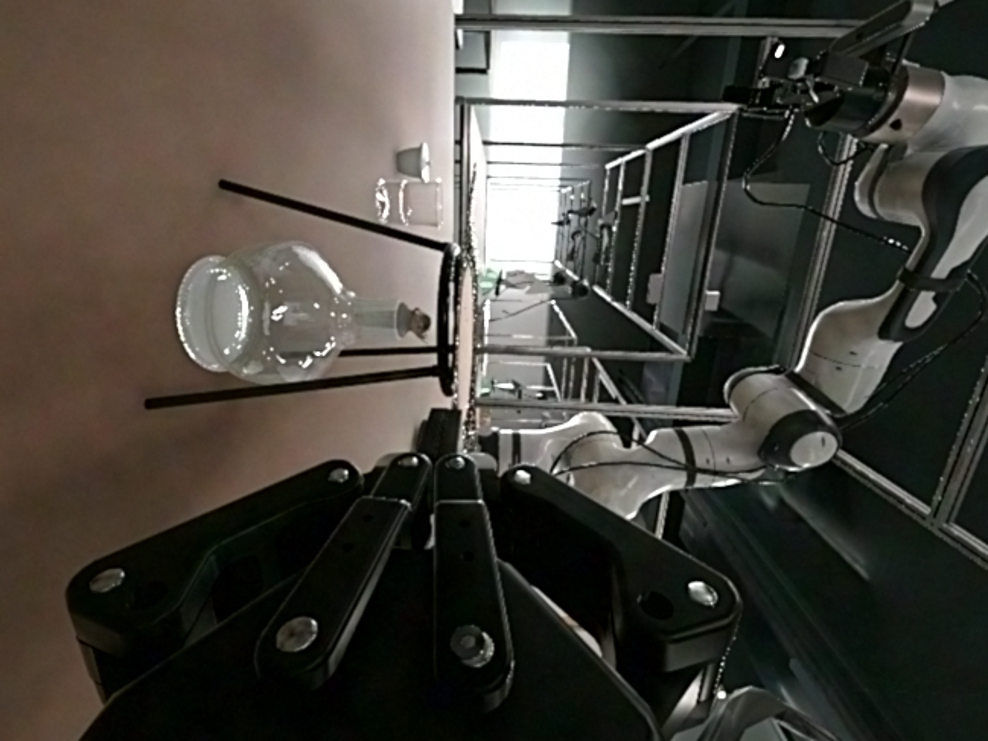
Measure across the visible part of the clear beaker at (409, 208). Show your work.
True span ≈ 5.0 cm
Edges: (409, 181), (409, 225)
Span in the image = 225 - 181 = 44 px
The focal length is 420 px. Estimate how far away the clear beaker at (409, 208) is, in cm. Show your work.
Depth = focal length × true span / span in the image = 420 × 5.0 / 44 = 47.7 cm
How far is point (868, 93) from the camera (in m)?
0.522
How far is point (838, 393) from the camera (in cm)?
69.0
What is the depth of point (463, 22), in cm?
119.8
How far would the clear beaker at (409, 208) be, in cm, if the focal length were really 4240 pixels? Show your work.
Depth = focal length × true span / span in the image = 4240 × 5.0 / 44 = 481.8 cm
